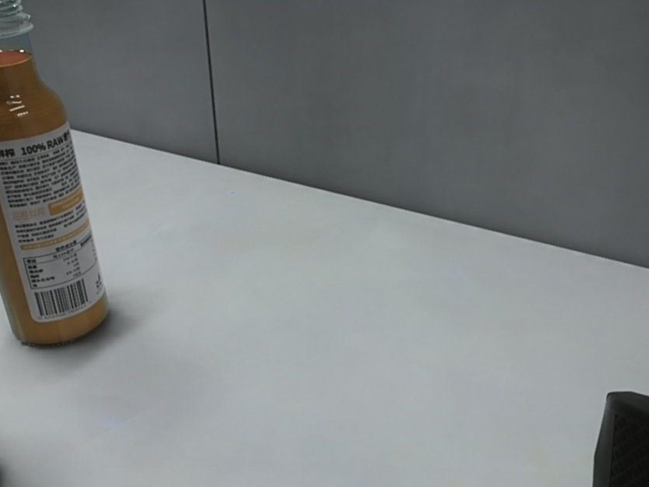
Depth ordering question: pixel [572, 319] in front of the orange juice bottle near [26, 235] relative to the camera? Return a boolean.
false
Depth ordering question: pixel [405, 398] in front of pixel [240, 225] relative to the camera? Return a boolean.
true
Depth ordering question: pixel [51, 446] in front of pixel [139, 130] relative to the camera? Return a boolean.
true
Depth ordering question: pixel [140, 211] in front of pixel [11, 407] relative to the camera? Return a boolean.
false
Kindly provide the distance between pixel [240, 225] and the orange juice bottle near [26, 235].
around 18 cm
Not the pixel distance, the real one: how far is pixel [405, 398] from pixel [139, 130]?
around 43 cm
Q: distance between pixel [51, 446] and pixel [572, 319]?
around 29 cm
